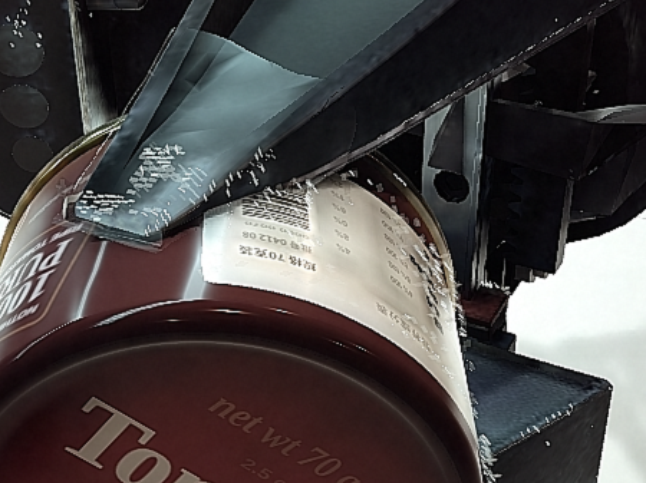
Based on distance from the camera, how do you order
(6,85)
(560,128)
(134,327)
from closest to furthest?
(134,327) < (560,128) < (6,85)

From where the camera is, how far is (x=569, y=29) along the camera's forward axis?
0.14m

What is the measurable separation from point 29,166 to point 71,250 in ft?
0.38

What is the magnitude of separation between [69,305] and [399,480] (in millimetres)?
34

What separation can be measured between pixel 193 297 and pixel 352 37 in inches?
1.78

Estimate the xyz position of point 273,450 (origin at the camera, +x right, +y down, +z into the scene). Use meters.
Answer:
(-0.004, 0.019, 0.105)

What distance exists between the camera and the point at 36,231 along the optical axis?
11.9cm

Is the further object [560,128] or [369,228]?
[560,128]

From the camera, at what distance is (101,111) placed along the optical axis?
0.730 feet

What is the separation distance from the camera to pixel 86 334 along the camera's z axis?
0.10 meters

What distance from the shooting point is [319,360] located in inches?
3.90

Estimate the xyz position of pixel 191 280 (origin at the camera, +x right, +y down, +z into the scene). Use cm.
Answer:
(-1.1, 0.3, 10.0)

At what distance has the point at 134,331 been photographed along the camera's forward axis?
0.10 m

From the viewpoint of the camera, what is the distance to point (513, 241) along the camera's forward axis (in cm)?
19.6

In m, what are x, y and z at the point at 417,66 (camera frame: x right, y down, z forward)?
(0.009, -0.018, 0.120)

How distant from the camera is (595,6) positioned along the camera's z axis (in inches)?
5.39

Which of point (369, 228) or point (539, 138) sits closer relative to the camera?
point (369, 228)

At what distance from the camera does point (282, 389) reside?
0.10 meters

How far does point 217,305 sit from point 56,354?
1.4 centimetres

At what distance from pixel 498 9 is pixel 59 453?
0.06 m

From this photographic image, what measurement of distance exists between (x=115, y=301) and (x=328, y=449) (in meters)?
0.02

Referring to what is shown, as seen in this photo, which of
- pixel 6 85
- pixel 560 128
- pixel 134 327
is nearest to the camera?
pixel 134 327

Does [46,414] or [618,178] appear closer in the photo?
[46,414]
